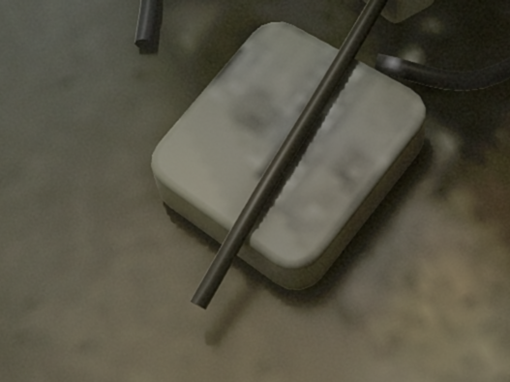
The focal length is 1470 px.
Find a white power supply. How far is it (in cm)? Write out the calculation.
Location: (298, 191)
Edges: (159, 192), (425, 116)
Size in the image = √((425 - 159)² + (192 - 116)²) = 277 px
Physical size ≈ 10.4 cm
Depth = focal length × physical size / size in the image = 1470 × 10.4 / 277 = 55.2 cm
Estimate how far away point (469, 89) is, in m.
0.581
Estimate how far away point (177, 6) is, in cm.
60.7
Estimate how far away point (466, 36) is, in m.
0.596
